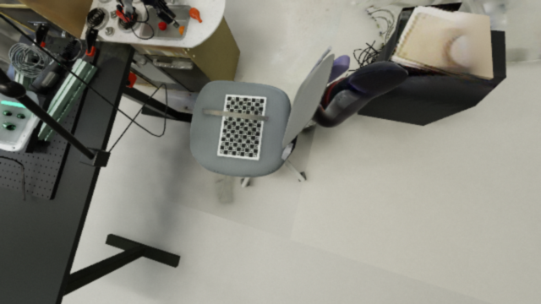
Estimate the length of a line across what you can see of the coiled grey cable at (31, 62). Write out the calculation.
Physical size ≈ 12.5 cm
Edges: (29, 45), (34, 77)
Apparent size = √((34 - 29)² + (77 - 45)²) = 32 px
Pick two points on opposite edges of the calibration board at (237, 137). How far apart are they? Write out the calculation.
Physical size ≈ 19.9 cm
Edges: (219, 135), (261, 141)
Apparent size = √((261 - 219)² + (141 - 135)²) = 42 px
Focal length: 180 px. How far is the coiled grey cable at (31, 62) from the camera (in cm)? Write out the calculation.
Distance = focal length × physical size / apparent size = 180 × 12.5 / 32 = 70.3 cm
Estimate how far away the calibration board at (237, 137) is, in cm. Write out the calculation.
Distance = focal length × physical size / apparent size = 180 × 19.9 / 42 = 85.3 cm
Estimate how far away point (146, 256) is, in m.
1.293
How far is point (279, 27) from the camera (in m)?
1.423
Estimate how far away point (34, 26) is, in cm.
94.7
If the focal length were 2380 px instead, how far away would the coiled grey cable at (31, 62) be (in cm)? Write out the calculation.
Distance = focal length × physical size / apparent size = 2380 × 12.5 / 32 = 929.7 cm
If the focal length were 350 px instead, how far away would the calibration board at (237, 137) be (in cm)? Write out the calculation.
Distance = focal length × physical size / apparent size = 350 × 19.9 / 42 = 165.8 cm
